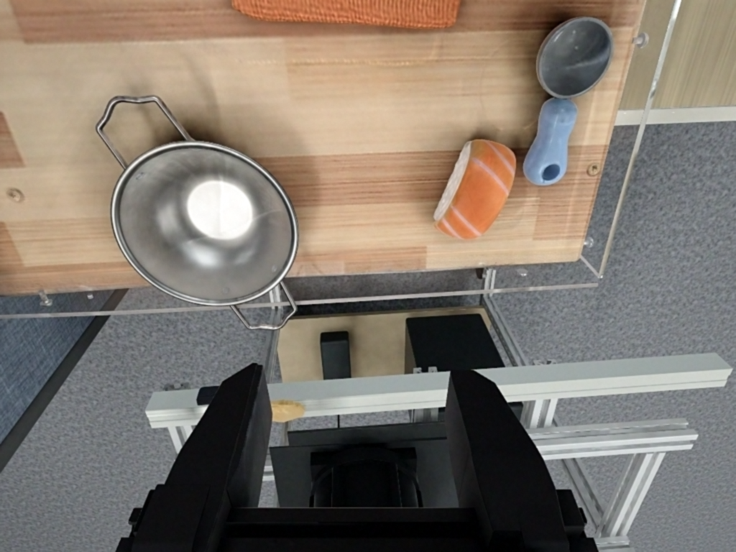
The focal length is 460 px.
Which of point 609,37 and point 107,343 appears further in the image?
point 107,343

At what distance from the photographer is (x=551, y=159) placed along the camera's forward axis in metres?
0.25

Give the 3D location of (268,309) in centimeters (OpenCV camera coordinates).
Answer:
(-22.4, 7.5, 103.1)

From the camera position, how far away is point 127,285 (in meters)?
0.29

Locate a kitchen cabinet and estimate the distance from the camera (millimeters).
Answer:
[689, 114], 377 millimeters

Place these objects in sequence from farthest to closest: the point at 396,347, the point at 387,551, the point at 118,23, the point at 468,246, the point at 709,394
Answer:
1. the point at 709,394
2. the point at 396,347
3. the point at 468,246
4. the point at 118,23
5. the point at 387,551

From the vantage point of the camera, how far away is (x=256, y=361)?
1.11 meters

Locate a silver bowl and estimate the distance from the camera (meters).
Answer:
(220,198), 0.264 meters

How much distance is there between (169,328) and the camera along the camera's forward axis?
1.04 metres

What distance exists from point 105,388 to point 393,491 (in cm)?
102.9

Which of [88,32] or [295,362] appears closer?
[88,32]

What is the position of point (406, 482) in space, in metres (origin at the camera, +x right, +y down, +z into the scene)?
(0.030, 0.162, 0.359)

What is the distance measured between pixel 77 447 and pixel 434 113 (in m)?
1.37

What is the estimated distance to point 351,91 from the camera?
24.0 cm

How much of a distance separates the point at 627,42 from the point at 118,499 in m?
1.60

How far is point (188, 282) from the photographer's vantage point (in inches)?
10.62

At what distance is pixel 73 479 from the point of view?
1.28 metres

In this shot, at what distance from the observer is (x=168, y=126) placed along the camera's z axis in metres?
0.24

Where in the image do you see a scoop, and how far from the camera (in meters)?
(573, 47), 0.234 meters

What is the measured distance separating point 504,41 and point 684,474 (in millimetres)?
1733
